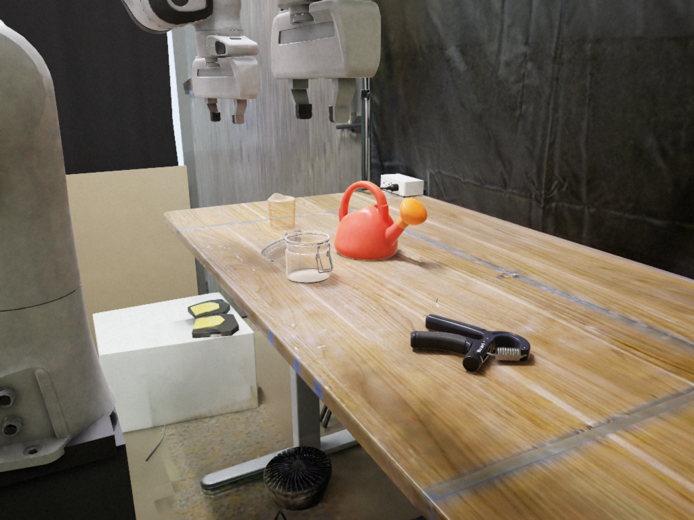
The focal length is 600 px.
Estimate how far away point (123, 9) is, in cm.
244.1
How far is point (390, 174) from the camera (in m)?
1.860
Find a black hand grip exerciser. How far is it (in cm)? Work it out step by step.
Location: (459, 337)
Edges: (410, 333), (527, 360)
Size in the image = sqrt((527 - 410)^2 + (360 - 333)^2) = 120 px
True size ≈ 15.2 cm
Depth = focal length * true size / size in the image = 600 * 15.2 / 120 = 76.0 cm
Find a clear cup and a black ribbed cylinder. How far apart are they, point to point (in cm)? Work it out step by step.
Clear cup: at (280, 202), depth ≈ 137.4 cm
Black ribbed cylinder: at (286, 478), depth ≈ 176.0 cm
Offset across the image ≈ 77.5 cm
Depth offset = 176.0 - 137.4 = 38.6 cm
Straight-line distance = sqrt(offset across the image^2 + depth offset^2) = sqrt(77.5^2 + 38.6^2) = 86.6 cm
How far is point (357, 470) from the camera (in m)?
1.923
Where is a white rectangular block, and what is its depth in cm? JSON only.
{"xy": [181, 347], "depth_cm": 211.2}
